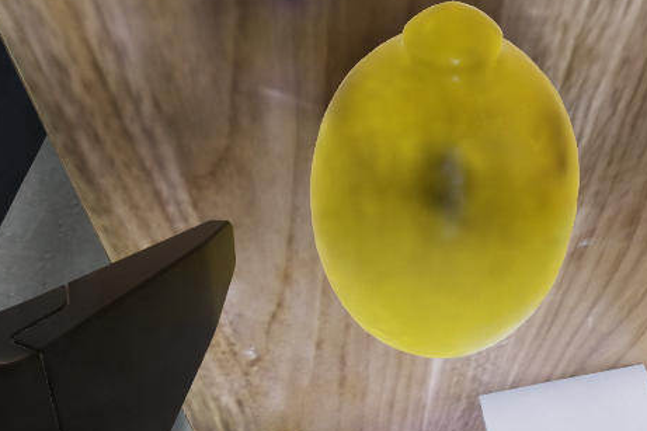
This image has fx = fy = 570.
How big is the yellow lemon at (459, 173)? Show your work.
Real size: about 5.9 cm
Endpoints: (336, 293), (552, 84)
Apparent size = sqrt((552 - 336)^2 + (293 - 84)^2) = 301 px
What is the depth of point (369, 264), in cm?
10.4
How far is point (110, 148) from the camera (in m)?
0.144
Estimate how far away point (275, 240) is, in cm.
17.6
